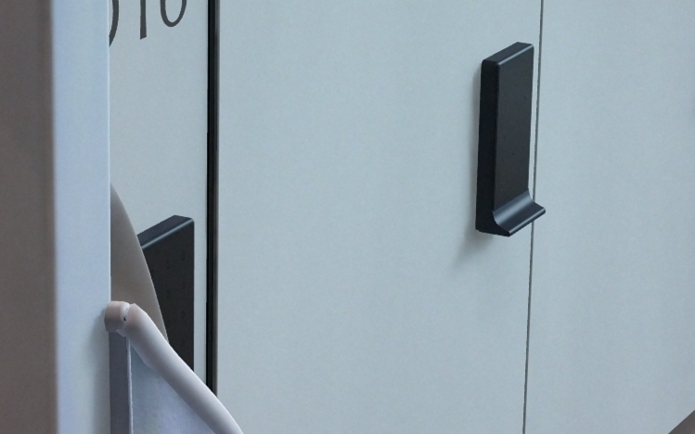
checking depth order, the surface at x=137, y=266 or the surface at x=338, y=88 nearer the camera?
The surface at x=137, y=266.
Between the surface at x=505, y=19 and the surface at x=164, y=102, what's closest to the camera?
The surface at x=164, y=102.
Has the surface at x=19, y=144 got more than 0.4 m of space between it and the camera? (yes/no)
Yes.
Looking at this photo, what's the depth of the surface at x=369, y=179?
1.53 m.
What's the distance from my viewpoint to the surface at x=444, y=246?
1.63 m.
